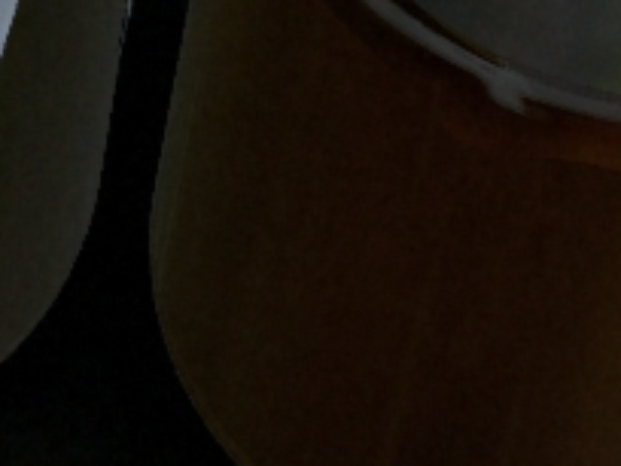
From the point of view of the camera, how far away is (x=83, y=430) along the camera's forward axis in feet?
2.46

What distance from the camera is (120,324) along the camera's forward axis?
75.6cm

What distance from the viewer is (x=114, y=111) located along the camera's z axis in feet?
2.52

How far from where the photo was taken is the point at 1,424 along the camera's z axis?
74.8cm
